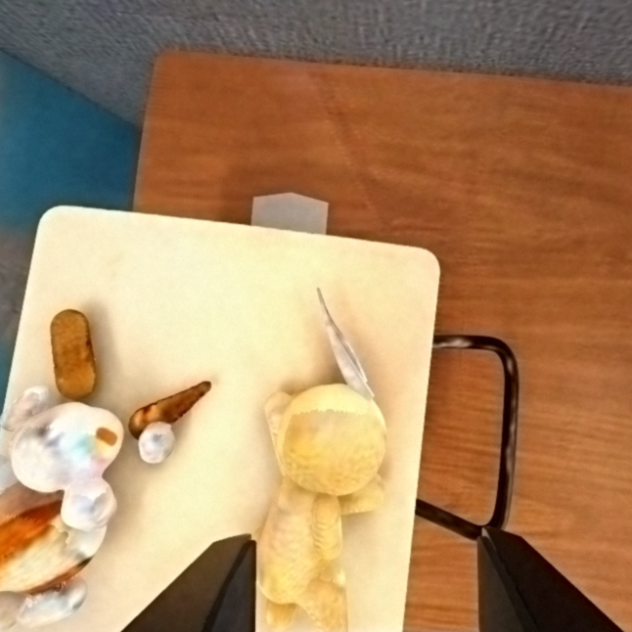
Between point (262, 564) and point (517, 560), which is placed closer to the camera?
point (517, 560)

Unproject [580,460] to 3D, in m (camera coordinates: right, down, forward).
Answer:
(0.166, 0.085, 0.222)

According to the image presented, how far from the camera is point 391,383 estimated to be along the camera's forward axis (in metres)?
0.13

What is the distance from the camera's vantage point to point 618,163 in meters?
0.20

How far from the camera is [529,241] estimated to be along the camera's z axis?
0.701ft

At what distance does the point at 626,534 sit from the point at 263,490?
23.3cm

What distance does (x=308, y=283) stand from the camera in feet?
0.44

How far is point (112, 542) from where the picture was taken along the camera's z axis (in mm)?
151

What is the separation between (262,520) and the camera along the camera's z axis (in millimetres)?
144

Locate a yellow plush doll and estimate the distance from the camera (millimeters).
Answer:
[335,444], 106 millimeters

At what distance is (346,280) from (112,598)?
0.440 feet

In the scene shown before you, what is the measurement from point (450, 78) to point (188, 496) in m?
0.26

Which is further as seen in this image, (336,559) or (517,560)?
(336,559)

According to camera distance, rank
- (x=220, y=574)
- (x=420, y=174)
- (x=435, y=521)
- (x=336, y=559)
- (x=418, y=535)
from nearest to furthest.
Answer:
1. (x=220, y=574)
2. (x=336, y=559)
3. (x=435, y=521)
4. (x=420, y=174)
5. (x=418, y=535)

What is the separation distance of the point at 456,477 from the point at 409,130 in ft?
0.73

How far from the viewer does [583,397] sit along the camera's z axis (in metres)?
0.22

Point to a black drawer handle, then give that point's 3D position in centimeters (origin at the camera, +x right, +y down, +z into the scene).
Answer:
[502,350], at (9.8, 1.5, 18.0)

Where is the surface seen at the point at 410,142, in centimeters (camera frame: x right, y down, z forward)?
(6.4, -11.7, 21.9)

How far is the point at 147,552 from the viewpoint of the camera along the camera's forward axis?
150 millimetres
